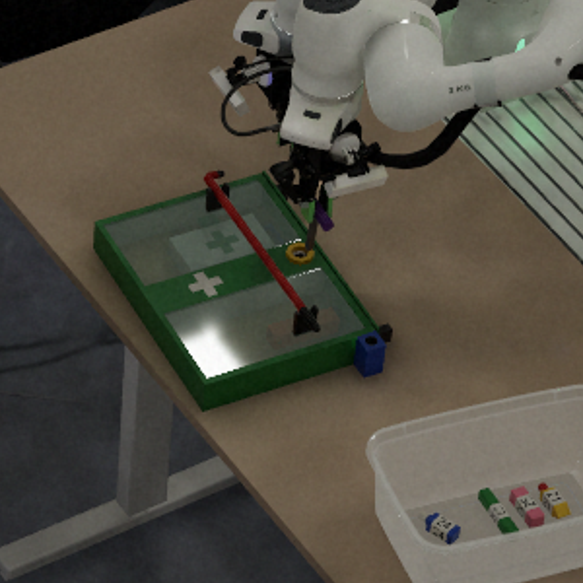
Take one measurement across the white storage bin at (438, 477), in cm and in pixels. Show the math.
Real span ≈ 22.5 cm
Edge pixels: (494, 400), (538, 577)
Apparent span = √((538 - 494)² + (577 - 400)²) = 182 px
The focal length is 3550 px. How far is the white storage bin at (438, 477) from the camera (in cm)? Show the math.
Depth = focal length × real span / apparent span = 3550 × 22.5 / 182 = 438.9 cm
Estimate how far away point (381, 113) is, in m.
4.224
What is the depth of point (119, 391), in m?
5.676
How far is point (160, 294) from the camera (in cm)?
451.3
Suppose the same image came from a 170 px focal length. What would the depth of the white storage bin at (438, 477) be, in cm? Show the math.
Depth = focal length × real span / apparent span = 170 × 22.5 / 182 = 21.0 cm
